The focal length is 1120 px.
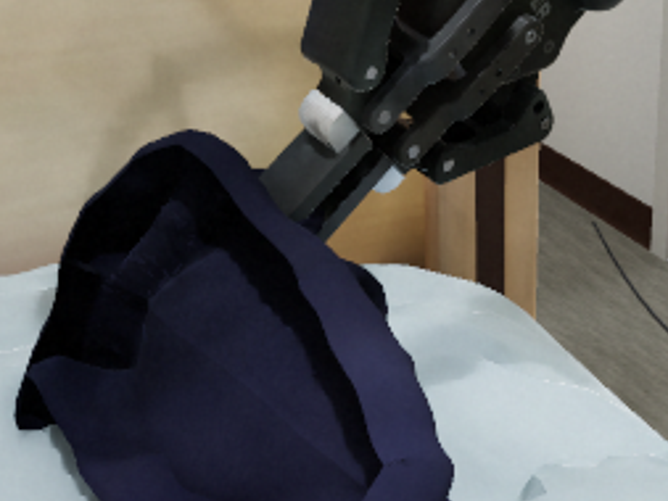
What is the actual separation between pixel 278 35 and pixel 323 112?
206 millimetres

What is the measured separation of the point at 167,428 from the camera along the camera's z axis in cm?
38.5

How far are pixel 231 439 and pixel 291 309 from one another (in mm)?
43

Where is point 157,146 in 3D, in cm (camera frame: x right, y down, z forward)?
(-5.8, -3.5, 38.8)

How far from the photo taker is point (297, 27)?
55.7cm

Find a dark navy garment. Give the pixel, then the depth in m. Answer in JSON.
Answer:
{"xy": [167, 370], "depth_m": 0.390}

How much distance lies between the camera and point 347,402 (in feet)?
1.10

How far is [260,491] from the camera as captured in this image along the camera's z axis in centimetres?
34.5

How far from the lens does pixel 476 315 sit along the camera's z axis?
52.1 centimetres

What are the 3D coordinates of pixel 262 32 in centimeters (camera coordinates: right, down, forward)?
(-3.4, -10.6, 55.2)

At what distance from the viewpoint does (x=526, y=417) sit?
17.64 inches

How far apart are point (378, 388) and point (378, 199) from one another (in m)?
0.33

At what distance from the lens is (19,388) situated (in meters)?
0.43

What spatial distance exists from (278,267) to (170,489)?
75 millimetres

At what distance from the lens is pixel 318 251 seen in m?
0.34
